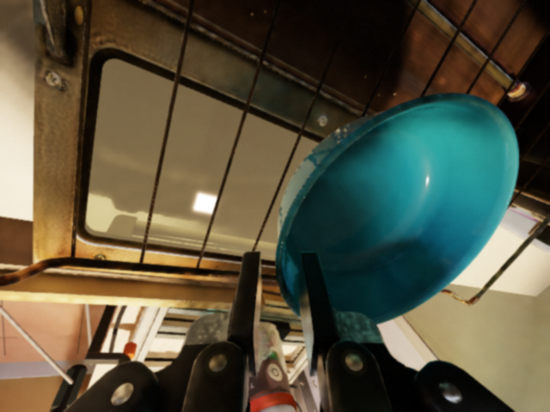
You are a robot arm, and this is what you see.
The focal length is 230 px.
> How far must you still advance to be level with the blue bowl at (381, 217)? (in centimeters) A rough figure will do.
about 5 centimeters
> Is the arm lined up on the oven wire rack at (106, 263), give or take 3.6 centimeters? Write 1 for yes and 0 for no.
0
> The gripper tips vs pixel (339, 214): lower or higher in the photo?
lower
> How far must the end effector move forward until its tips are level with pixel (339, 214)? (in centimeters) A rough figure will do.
about 4 centimeters
